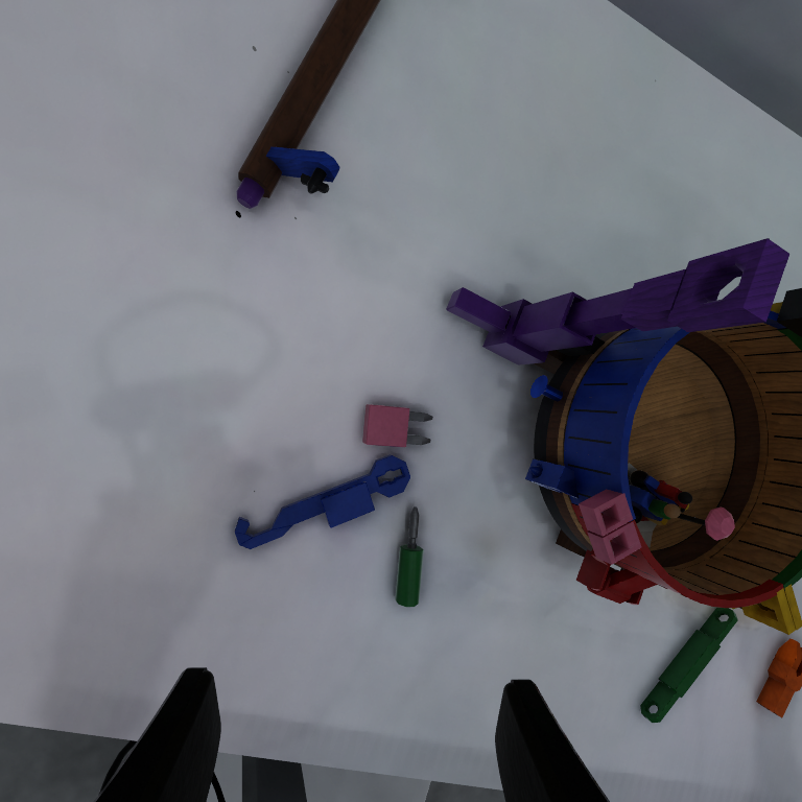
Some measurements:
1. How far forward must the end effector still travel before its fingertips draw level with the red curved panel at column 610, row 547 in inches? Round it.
6in
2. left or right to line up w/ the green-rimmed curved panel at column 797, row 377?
right
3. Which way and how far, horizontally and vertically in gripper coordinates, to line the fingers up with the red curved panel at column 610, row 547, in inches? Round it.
6in to the right; 3in down
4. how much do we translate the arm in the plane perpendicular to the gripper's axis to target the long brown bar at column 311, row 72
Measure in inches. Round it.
1in to the left; 7in up
